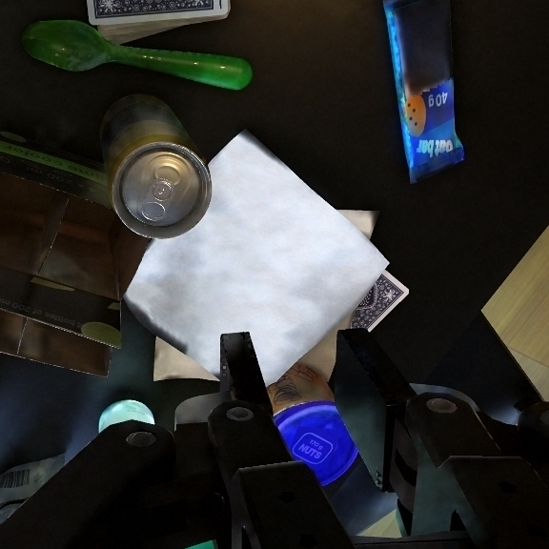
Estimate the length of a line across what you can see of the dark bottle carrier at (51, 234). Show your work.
Real span ≈ 14.4 cm
Endpoints: (11, 355), (79, 155)
Apparent span = √((79 - 11)² + (355 - 155)²) = 211 px
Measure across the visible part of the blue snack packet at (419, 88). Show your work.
Real span ≈ 4.1 cm
Endpoints: (396, 92), (453, 83)
Apparent span = √((453 - 396)² + (92 - 83)²) = 58 px
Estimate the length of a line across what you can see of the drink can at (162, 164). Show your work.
Real span ≈ 5.5 cm
Endpoints: (105, 173), (203, 158)
Apparent span = √((203 - 105)² + (173 - 158)²) = 99 px
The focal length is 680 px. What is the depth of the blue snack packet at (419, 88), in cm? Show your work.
Depth = focal length × real span / apparent span = 680 × 4.1 / 58 = 48.1 cm
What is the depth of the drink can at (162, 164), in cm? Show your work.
Depth = focal length × real span / apparent span = 680 × 5.5 / 99 = 37.8 cm
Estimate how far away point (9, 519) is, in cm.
9.8
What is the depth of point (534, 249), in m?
1.459
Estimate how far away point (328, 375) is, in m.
0.603
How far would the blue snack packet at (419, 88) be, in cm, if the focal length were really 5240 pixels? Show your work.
Depth = focal length × real span / apparent span = 5240 × 4.1 / 58 = 370.4 cm
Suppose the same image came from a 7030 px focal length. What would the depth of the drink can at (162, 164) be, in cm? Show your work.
Depth = focal length × real span / apparent span = 7030 × 5.5 / 99 = 390.6 cm
